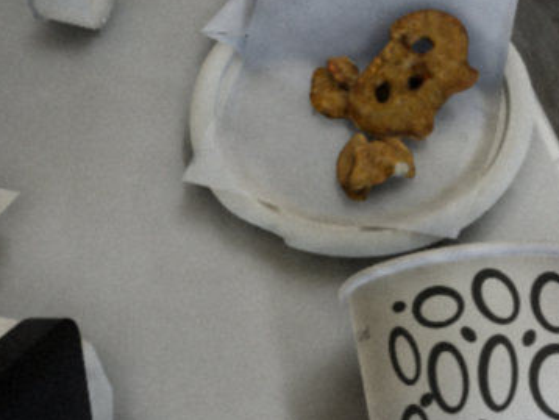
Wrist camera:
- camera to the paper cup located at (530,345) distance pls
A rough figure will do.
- 15 centimeters from the camera.
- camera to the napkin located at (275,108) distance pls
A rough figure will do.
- 28 centimeters from the camera.
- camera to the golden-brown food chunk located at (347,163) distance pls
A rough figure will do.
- 26 centimeters from the camera.
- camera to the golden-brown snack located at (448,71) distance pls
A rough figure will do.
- 26 centimeters from the camera.
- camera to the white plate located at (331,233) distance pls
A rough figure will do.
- 24 centimeters from the camera.
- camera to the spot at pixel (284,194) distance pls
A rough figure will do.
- 26 centimeters from the camera.
